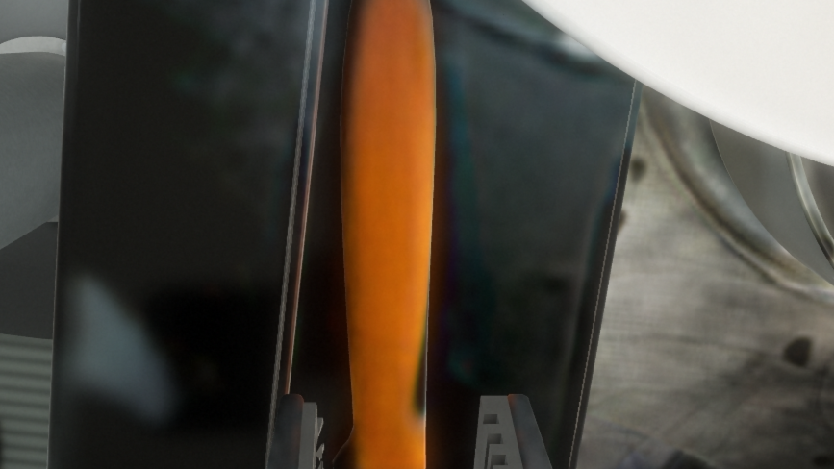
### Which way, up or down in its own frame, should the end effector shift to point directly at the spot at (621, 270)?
down

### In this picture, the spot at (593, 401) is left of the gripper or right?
right

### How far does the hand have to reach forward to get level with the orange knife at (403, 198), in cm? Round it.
4

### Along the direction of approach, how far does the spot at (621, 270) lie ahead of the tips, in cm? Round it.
18

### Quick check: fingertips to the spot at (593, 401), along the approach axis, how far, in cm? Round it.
16

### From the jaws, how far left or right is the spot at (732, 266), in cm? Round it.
right 14

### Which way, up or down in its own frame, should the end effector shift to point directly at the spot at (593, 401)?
down

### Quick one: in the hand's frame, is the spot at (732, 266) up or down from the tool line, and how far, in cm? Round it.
down 8

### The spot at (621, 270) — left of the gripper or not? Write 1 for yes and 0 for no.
0

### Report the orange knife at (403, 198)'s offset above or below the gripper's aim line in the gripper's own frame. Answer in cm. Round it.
up 3

